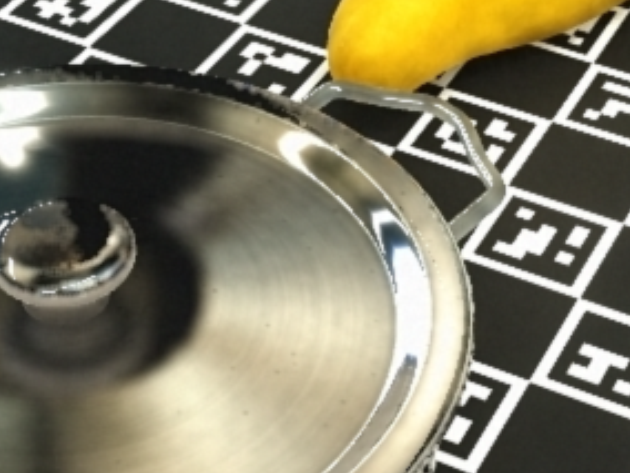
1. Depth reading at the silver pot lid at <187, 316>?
approximately 218 mm
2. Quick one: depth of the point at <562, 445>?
approximately 248 mm
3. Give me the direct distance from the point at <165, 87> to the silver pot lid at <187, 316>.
approximately 47 mm
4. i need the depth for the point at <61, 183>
approximately 239 mm
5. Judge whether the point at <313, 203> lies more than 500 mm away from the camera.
no
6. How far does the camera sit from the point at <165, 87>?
approximately 254 mm
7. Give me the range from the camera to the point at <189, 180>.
approximately 241 mm
